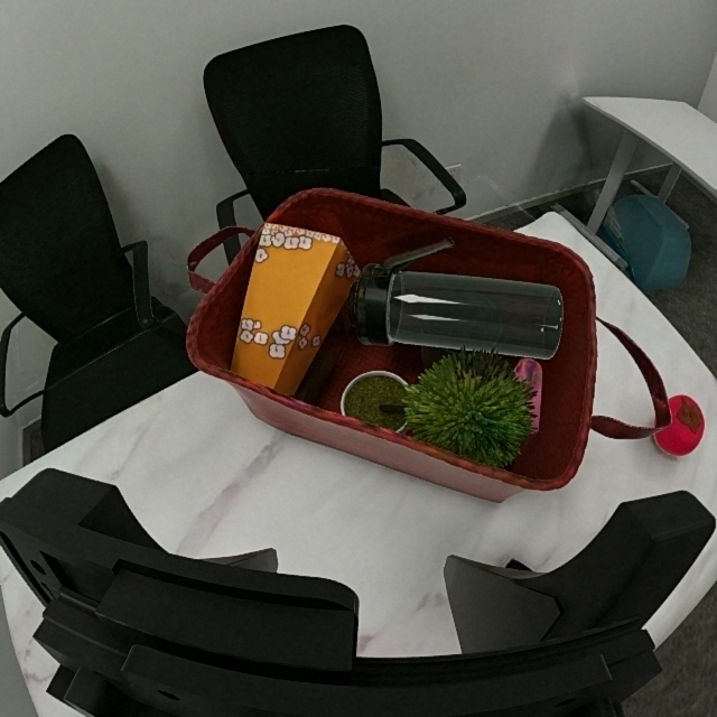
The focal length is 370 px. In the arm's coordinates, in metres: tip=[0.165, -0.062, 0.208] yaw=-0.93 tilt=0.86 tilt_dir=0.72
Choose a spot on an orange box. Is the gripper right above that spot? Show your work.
Orange box: at (279, 350)
Spot straight below the gripper: (379, 555)
Gap right in the picture ≈ -0.106 m
Gap up in the picture ≈ 0.195 m
Picture right, in the arm's axes = (cos(yaw), sin(yaw)) = (cos(-0.93), sin(-0.93)) = (0.598, -0.802)
Picture up, in the arm's axes = (-sin(yaw), cos(yaw)) = (0.802, 0.598)
Move = gap right · picture right + gap up · picture up = -0.106 · (0.598, -0.802) + 0.195 · (0.802, 0.598) = (0.093, 0.202) m
Goal = tip + move = (0.165, -0.062) + (0.093, 0.202) = (0.258, 0.140) m
Distance to move = √(0.093² + 0.202²) = 0.222 m
Lined up (within 0.02 m)? 0.222 ≥ 0.02, so no
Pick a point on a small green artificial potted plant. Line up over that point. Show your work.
Small green artificial potted plant: at (463, 422)
Spot straight below the gripper: (379, 555)
Gap right in the picture ≈ 0.063 m
Gap up in the picture ≈ 0.096 m
Picture right, in the arm's axes = (cos(yaw), sin(yaw)) = (cos(-0.93), sin(-0.93)) = (0.598, -0.802)
Picture up, in the arm's axes = (-sin(yaw), cos(yaw)) = (0.802, 0.598)
Move = gap right · picture right + gap up · picture up = 0.063 · (0.598, -0.802) + 0.096 · (0.802, 0.598) = (0.115, 0.007) m
Goal = tip + move = (0.165, -0.062) + (0.115, 0.007) = (0.280, -0.055) m
Distance to move = √(0.115² + 0.007²) = 0.115 m
Lined up before moving (within 0.02 m)? 0.115 ≥ 0.02, so no
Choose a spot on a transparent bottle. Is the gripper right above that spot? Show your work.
Transparent bottle: at (503, 325)
Spot straight below the gripper: (379, 555)
Gap right in the picture ≈ 0.113 m
Gap up in the picture ≈ 0.195 m
Picture right, in the arm's axes = (cos(yaw), sin(yaw)) = (cos(-0.93), sin(-0.93)) = (0.598, -0.802)
Picture up, in the arm's axes = (-sin(yaw), cos(yaw)) = (0.802, 0.598)
Move = gap right · picture right + gap up · picture up = 0.113 · (0.598, -0.802) + 0.195 · (0.802, 0.598) = (0.224, 0.026) m
Goal = tip + move = (0.165, -0.062) + (0.224, 0.026) = (0.389, -0.036) m
Distance to move = √(0.224² + 0.026²) = 0.226 m
Lined up (within 0.02 m)? 0.226 ≥ 0.02, so no
